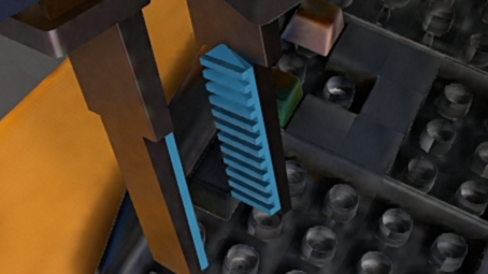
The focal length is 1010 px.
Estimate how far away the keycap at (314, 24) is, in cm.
36.4
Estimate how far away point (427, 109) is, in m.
0.37
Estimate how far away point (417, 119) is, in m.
0.36
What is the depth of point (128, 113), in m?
0.24
